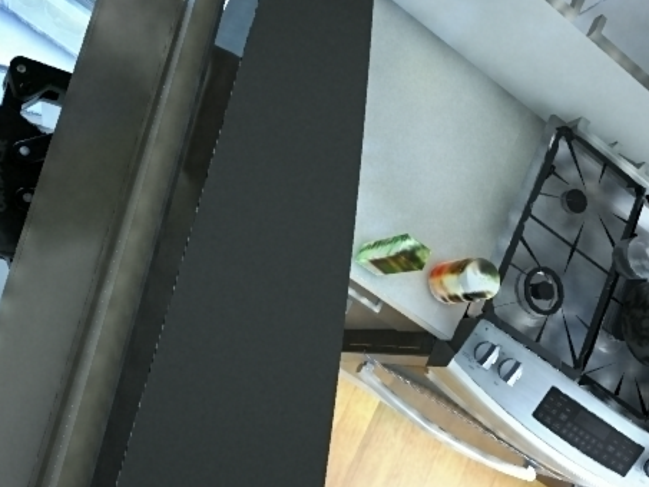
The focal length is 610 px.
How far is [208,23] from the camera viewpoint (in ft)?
0.92

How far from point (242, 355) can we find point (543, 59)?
1.31 metres

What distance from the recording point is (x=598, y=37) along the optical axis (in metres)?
0.86

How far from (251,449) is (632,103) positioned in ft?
4.54

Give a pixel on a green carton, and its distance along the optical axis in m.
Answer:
(403, 247), 1.124 m

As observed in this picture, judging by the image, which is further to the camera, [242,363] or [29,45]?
[29,45]

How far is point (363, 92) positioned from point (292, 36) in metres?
0.04

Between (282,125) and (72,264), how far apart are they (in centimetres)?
11.5

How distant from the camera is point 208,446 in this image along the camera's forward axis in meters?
0.24

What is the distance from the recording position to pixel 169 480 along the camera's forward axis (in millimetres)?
231

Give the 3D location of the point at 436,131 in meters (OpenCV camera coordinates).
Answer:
(0.253, -0.257, 1.406)

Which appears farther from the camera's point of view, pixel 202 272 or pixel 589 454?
pixel 589 454

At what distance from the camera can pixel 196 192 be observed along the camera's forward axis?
304 mm

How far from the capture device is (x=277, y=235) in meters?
0.26

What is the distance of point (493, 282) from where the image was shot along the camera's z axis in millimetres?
1247

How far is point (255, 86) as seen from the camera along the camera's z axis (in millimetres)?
269

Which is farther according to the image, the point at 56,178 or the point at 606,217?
the point at 606,217

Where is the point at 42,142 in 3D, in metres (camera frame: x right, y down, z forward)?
(-0.152, -0.054, 0.314)
